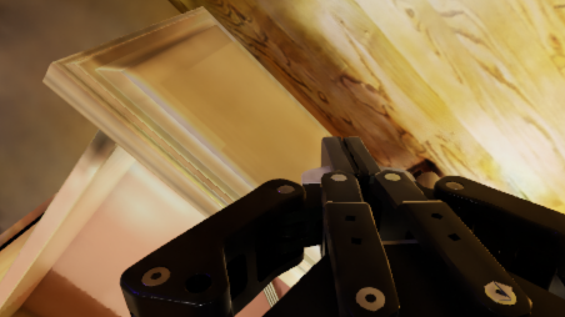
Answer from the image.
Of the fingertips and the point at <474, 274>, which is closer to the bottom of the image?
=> The point at <474, 274> is nearer the bottom of the image than the fingertips.
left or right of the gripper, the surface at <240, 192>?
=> Easy: left.
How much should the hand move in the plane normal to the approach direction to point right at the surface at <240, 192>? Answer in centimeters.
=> It's 4.6cm to the left and 2.2cm down in the gripper's frame.
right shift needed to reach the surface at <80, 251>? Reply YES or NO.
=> NO
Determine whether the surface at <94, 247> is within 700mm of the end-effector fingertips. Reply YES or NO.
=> YES
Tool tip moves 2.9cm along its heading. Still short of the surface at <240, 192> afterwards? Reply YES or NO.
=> NO
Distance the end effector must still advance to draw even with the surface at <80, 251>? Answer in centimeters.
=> 20.7cm ahead.
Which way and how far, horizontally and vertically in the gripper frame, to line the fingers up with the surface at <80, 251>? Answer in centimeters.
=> Go 24.8cm to the left and 19.8cm down.
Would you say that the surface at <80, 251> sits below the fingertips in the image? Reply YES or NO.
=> YES.
